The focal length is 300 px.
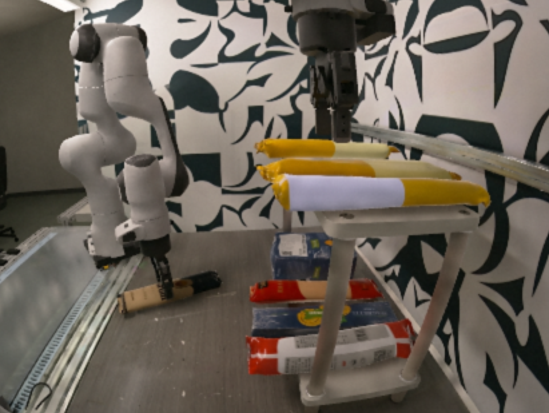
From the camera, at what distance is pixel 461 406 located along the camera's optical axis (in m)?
0.370

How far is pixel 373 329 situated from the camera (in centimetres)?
45.7

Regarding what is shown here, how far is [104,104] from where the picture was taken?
0.695 metres

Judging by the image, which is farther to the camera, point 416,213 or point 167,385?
point 167,385

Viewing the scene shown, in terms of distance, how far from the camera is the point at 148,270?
820 millimetres

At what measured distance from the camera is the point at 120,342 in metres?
0.528

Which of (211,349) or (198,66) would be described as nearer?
(211,349)

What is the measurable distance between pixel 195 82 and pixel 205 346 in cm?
86.7

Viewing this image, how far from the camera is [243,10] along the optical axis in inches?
35.93

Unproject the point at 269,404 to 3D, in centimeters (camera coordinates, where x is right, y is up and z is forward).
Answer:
(-0.4, -33.2, 42.3)

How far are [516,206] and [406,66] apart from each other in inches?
17.50

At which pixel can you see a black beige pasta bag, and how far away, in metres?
[132, 300], 0.632 metres

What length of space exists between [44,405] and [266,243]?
0.811 metres

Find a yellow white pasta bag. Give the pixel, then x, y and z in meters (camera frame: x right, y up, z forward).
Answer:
(373, 193), at (0.103, 0.014, 0.297)

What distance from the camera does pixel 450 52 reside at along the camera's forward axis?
469 millimetres

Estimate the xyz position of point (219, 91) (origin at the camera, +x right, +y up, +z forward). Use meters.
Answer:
(-0.194, 0.416, 1.005)

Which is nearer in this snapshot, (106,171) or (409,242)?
(409,242)

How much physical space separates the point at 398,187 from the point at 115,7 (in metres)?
1.168

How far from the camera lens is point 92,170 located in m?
0.728
